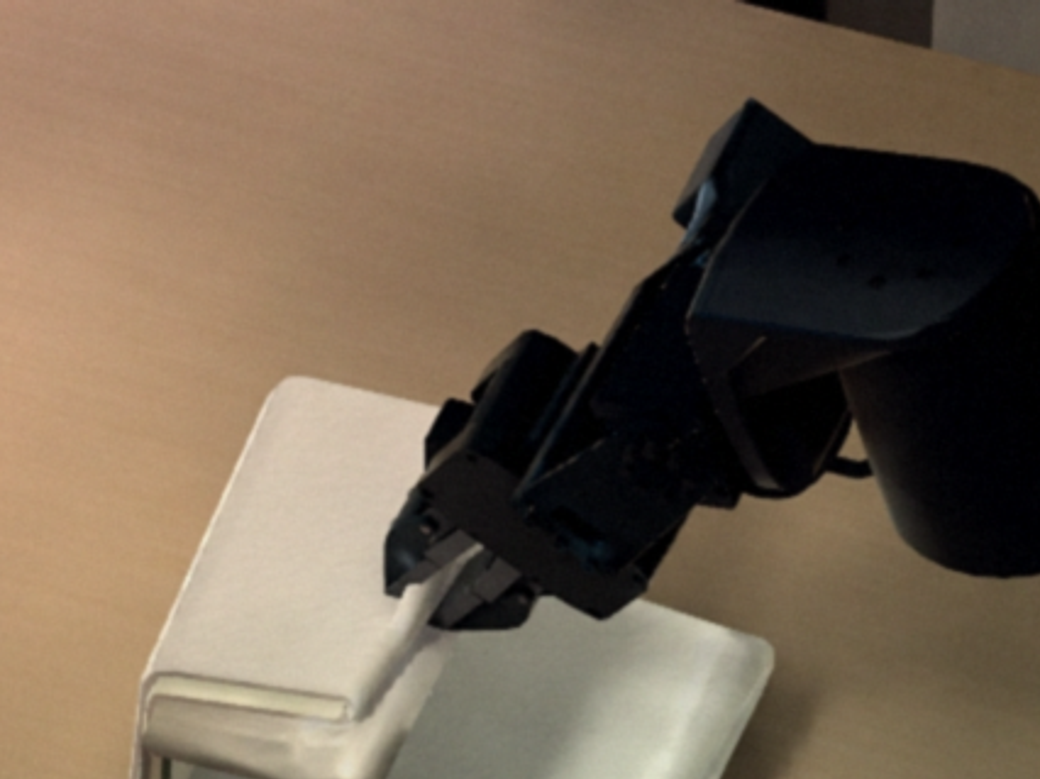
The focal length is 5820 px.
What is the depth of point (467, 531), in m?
1.933
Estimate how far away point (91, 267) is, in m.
2.255
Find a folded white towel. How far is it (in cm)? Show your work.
Position in the image: (318, 653)
Endpoints: (178, 592), (424, 702)
Size in pixels = sqrt((424 - 178)^2 + (702 - 592)^2) = 269 px
Real size ≈ 9.7 cm
Depth = focal length * real size / size in pixels = 5820 * 9.7 / 269 = 209.9 cm
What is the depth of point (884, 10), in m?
2.489
